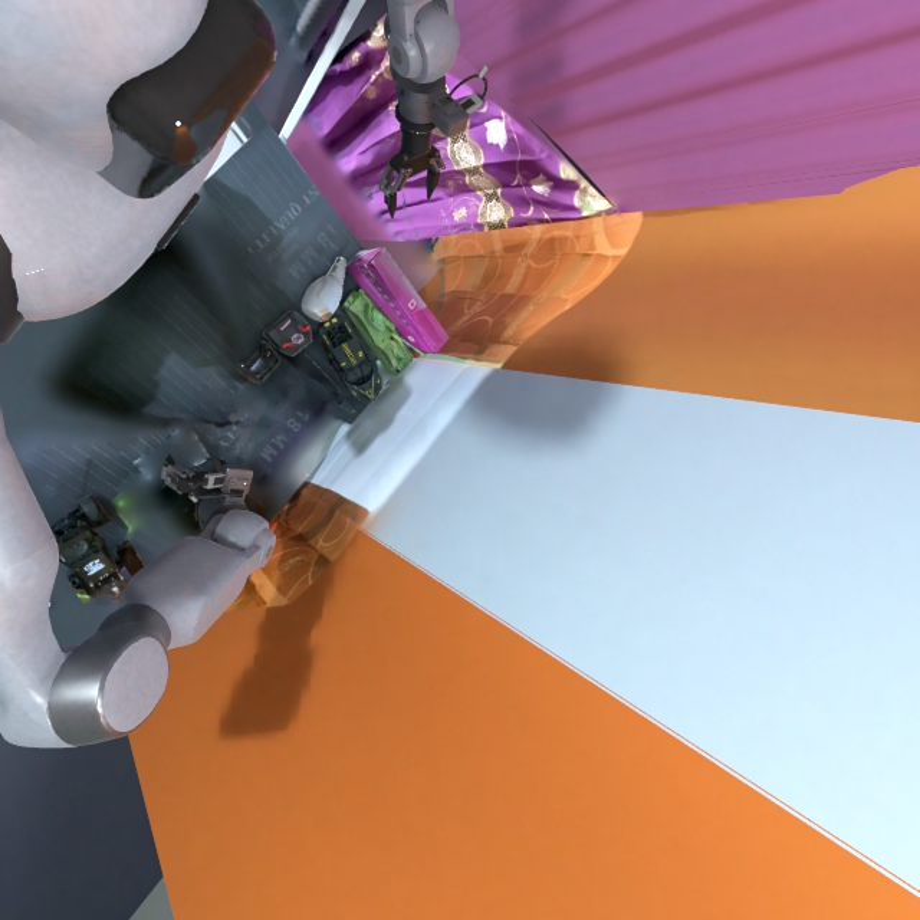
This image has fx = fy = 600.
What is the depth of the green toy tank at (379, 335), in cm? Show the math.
Real span: about 20.9 cm
Endpoints: (346, 299), (407, 365)
Span in the image = sqrt((407 - 346)^2 + (365 - 299)^2) = 90 px
Depth = focal length * real span / span in the image = 600 * 20.9 / 90 = 139.3 cm
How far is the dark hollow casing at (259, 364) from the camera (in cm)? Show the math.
Real span: about 7.8 cm
Endpoints: (248, 377), (274, 350)
Span in the image = sqrt((274 - 248)^2 + (377 - 350)^2) = 37 px
Depth = focal length * real span / span in the image = 600 * 7.8 / 37 = 126.5 cm
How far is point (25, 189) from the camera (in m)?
0.416
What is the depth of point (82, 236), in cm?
45.6
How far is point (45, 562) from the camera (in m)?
0.514
